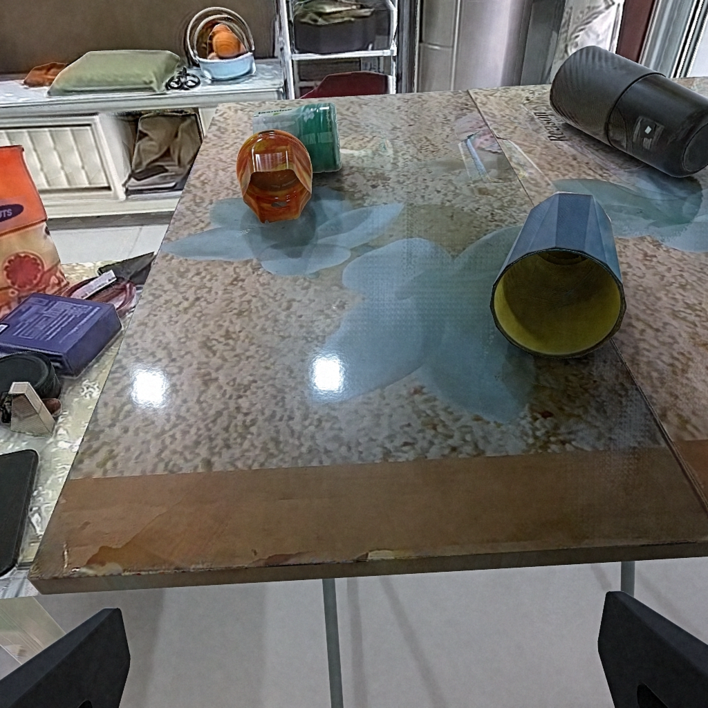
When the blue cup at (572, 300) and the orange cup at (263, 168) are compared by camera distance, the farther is the orange cup.
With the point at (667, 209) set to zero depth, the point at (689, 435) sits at -7 in.
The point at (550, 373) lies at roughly 14 in from the camera.
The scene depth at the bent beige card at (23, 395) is 27 in.
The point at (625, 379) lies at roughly 14 in from the camera.
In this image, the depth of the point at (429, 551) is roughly 11 in.
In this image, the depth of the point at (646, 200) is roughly 21 in.
